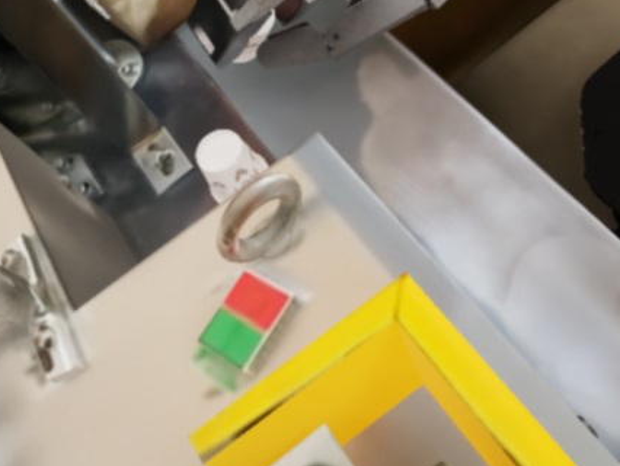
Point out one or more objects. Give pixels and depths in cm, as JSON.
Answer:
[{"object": "red button", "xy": [246, 299], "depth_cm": 30.4}, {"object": "green button", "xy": [232, 328], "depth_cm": 30.1}, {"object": "yellow guard box", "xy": [354, 353], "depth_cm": 21.3}]

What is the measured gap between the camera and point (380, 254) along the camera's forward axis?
30.9cm

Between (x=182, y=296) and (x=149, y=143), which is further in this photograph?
(x=149, y=143)

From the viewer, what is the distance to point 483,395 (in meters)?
0.197

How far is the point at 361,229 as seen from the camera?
316 mm

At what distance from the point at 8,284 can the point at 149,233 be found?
252 millimetres

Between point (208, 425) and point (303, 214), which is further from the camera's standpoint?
point (303, 214)

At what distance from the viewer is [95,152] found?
2.021 feet

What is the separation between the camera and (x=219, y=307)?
30.7 centimetres

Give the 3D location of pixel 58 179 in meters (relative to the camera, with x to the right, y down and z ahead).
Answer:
(-0.186, -0.039, 0.493)

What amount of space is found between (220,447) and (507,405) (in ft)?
0.275

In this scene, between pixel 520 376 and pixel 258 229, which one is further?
pixel 258 229

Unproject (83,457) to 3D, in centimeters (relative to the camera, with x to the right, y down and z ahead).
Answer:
(-10.2, 10.1, 30.7)

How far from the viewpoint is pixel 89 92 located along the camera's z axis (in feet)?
1.747

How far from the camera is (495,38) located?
1.331 m

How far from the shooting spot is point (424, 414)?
277mm

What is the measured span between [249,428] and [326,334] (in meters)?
0.037

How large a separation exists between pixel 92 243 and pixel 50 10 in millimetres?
168
